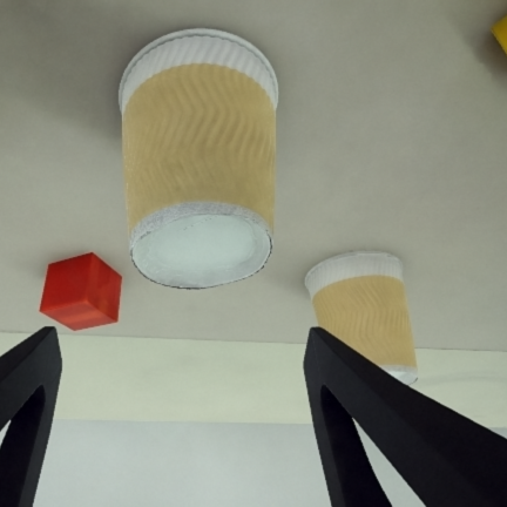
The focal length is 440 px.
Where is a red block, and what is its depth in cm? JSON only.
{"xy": [73, 279], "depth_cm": 30.0}
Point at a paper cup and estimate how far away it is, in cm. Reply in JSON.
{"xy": [170, 120], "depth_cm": 15.2}
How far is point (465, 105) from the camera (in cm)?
20.2
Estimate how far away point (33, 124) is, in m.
0.210
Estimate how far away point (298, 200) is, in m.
0.259
